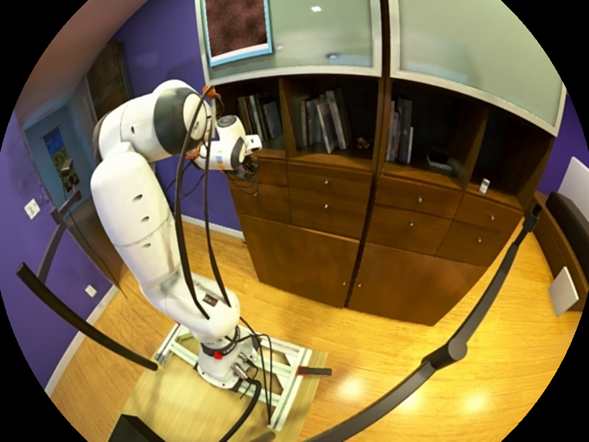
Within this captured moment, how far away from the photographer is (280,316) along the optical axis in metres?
1.410

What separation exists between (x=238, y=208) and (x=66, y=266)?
1721 millimetres

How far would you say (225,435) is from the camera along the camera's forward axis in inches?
12.82

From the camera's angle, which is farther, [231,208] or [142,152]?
[231,208]

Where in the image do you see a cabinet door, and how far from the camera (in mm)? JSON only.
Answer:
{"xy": [323, 274], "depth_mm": 1210}

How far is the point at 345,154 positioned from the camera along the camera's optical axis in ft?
2.762

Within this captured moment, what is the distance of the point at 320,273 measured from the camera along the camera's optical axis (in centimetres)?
121.2

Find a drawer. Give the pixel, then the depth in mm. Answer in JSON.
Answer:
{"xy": [317, 207], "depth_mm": 922}

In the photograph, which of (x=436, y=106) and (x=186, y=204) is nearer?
(x=436, y=106)

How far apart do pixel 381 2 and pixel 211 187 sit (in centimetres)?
177.5

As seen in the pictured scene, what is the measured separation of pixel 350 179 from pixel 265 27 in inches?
25.72

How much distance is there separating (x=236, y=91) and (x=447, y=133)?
1079 mm

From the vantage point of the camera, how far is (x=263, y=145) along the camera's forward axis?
3.238ft

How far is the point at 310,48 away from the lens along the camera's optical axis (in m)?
0.508

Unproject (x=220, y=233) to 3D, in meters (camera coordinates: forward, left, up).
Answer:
(2.143, 0.795, -0.133)

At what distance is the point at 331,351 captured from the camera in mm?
1175

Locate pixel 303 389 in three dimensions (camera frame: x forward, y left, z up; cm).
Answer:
(49.8, -2.9, -52.1)

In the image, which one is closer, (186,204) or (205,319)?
(205,319)

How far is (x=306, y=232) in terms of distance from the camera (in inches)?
40.82
